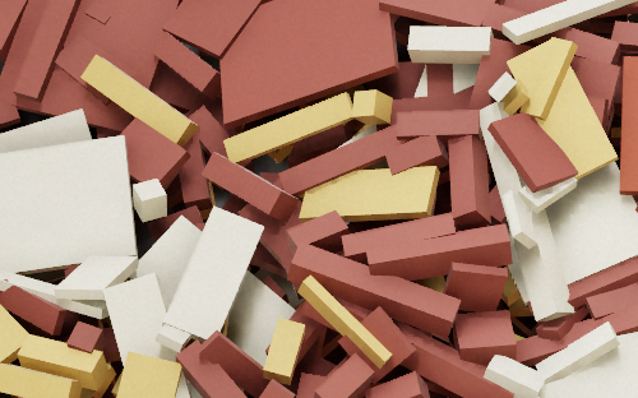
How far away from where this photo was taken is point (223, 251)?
50.8 cm

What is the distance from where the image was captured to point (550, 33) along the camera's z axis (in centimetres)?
51.8

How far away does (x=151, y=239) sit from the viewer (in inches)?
21.42

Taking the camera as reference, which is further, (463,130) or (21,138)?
(21,138)

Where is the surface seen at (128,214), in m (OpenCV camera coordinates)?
(-0.037, 0.003, 0.526)

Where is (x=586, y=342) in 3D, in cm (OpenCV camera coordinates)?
(4.9, 2.6, 49.5)

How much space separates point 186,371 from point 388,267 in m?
0.042

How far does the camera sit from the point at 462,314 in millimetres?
503

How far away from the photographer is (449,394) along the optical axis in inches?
19.90

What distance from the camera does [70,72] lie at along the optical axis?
21.60 inches

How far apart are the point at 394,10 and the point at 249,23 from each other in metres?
0.033

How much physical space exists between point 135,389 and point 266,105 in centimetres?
6.6

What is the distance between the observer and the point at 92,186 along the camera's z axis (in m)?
0.529

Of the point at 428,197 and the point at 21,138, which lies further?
the point at 21,138

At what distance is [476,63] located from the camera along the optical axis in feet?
1.708

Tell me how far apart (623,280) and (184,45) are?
10.7 centimetres

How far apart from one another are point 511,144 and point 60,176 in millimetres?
91

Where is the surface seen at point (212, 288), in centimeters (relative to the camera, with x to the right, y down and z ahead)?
(-2.0, 1.7, 50.4)

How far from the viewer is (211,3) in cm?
54.6

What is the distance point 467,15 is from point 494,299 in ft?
0.190

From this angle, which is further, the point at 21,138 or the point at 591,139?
the point at 21,138
